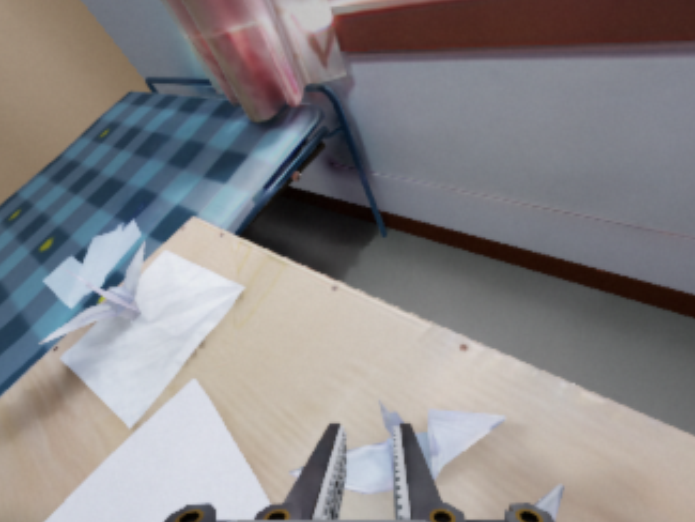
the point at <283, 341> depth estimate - 39.1 cm
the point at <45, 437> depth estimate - 42.8 cm
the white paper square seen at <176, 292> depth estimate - 51.9 cm
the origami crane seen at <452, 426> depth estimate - 21.2 cm
